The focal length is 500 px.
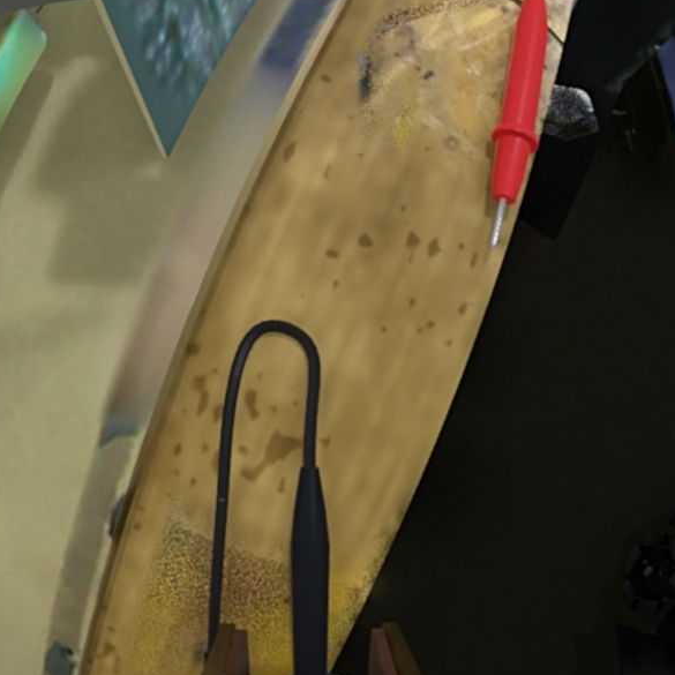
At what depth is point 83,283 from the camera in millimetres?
120

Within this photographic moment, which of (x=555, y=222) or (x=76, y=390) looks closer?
(x=76, y=390)

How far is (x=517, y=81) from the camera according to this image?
136mm

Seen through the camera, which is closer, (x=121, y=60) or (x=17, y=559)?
(x=121, y=60)

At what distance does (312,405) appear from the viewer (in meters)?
0.131

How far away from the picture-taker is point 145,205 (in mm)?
122

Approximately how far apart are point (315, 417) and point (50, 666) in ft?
0.382

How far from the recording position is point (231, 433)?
0.431 ft

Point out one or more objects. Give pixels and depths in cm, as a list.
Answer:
- red multimeter probe [530, 67]: 13.5 cm
- beige rectangular board [72, 16]: 12.3 cm

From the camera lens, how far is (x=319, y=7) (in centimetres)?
12.8

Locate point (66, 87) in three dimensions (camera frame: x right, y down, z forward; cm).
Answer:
(-7.7, -7.8, 12.2)

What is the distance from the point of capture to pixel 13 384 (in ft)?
0.384

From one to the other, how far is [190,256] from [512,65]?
0.115 m

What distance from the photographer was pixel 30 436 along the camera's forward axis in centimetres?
11.7

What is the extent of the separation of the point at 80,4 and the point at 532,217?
0.386 metres

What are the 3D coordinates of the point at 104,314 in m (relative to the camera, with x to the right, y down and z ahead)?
(-0.060, -0.008, 0.120)

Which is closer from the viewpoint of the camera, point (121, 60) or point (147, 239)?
point (121, 60)

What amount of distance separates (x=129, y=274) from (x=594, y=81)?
527 mm
